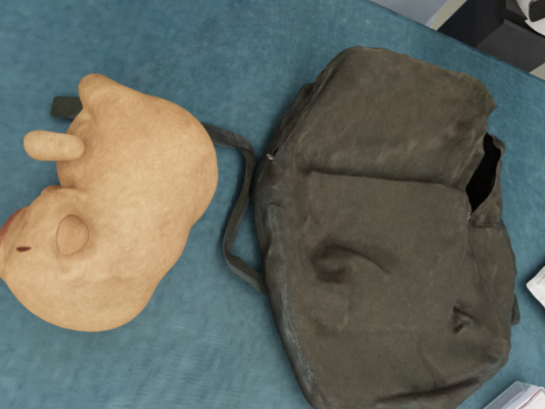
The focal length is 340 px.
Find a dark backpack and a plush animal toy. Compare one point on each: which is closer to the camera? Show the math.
Dark backpack: pixel (431, 287), depth ≈ 40.9 cm
Plush animal toy: pixel (125, 146), depth ≈ 25.2 cm
Comparison: 25.2 < 40.9
Closer: plush animal toy
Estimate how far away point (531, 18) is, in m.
0.34
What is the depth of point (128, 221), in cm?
23.5
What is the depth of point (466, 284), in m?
0.43
